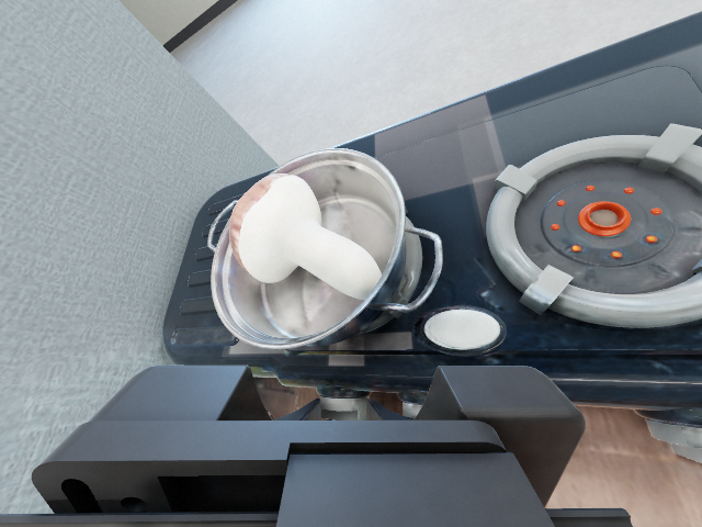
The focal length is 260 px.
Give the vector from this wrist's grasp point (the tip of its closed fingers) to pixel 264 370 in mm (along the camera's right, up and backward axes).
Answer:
(-47, 16, -9)

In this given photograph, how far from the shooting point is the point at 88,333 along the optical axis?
17.7cm

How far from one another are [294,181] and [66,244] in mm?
177

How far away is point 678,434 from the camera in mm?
85

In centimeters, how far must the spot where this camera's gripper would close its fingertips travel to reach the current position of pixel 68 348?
18.3

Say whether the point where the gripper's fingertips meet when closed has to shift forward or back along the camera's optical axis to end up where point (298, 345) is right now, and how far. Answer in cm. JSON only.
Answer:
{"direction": "back", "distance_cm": 5.2}

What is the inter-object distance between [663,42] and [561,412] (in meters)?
0.191

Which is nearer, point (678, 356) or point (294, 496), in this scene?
point (294, 496)

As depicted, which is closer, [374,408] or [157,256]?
[374,408]

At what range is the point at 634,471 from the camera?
0.107 metres

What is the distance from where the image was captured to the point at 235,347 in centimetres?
16.6

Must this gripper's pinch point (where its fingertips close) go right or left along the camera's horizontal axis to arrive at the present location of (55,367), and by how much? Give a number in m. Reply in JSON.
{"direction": "left", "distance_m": 0.181}

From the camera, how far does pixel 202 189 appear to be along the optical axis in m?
0.276

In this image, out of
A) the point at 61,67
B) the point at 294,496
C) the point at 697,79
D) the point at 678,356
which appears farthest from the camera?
the point at 61,67

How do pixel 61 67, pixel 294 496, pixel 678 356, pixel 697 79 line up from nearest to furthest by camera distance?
pixel 294 496, pixel 678 356, pixel 697 79, pixel 61 67

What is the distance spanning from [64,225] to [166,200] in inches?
3.00

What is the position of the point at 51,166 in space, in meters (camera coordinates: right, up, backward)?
(-0.203, 0.066, -0.173)

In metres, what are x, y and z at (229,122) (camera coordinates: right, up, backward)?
(-0.155, 0.180, -0.327)

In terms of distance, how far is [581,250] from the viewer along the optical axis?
10.0cm

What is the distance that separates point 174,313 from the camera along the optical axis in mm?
207

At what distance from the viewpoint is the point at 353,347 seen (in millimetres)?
129

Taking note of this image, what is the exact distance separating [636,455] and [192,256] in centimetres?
29.9

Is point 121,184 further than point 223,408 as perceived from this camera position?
Yes

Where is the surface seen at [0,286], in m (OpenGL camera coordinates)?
(-0.202, -0.013, -0.147)

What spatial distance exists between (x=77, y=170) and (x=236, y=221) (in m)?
0.170

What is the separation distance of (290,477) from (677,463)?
0.166 meters

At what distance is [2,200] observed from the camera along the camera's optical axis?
0.500 feet
